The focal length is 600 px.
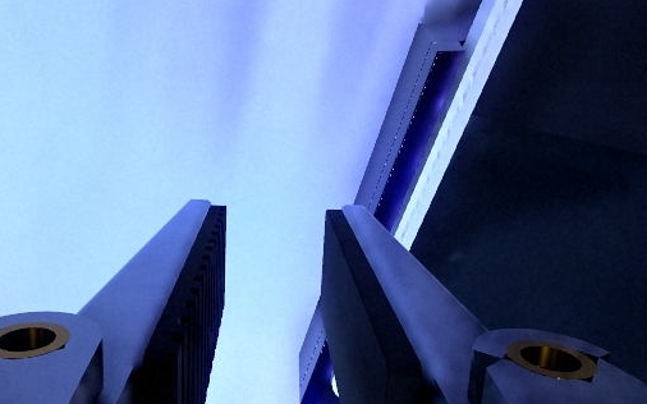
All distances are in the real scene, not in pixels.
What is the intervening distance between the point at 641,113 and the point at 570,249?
43 mm

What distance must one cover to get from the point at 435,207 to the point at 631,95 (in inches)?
2.15

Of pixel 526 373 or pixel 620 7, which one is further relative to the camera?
pixel 620 7

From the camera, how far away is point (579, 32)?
0.15 metres

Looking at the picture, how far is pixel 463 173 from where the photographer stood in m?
0.17

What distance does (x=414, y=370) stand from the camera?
0.05m

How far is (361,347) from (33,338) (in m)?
0.04

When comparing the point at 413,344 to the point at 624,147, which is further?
the point at 624,147

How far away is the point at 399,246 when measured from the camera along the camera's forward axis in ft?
0.29

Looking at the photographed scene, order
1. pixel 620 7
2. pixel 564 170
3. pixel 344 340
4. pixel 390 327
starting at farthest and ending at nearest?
pixel 564 170 > pixel 620 7 > pixel 344 340 > pixel 390 327

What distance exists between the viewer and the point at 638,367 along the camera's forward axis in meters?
0.21

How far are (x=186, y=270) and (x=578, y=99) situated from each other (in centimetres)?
12.0

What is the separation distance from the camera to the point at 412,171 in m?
0.16

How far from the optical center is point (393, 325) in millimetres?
62

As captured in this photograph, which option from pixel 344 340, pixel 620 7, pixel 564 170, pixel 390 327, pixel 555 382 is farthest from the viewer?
pixel 564 170

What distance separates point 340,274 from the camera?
88 millimetres

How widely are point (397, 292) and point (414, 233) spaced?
0.10 m

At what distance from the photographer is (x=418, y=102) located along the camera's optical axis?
14.7 centimetres

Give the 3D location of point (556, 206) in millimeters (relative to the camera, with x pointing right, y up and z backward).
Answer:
(64, -1, -174)

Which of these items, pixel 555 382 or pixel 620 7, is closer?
pixel 555 382

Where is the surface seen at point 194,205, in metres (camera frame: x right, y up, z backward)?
(-0.023, -0.001, -0.107)

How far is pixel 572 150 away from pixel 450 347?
12.4 centimetres

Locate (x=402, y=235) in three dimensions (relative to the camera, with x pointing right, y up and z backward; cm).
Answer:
(2.2, -1.0, -17.0)
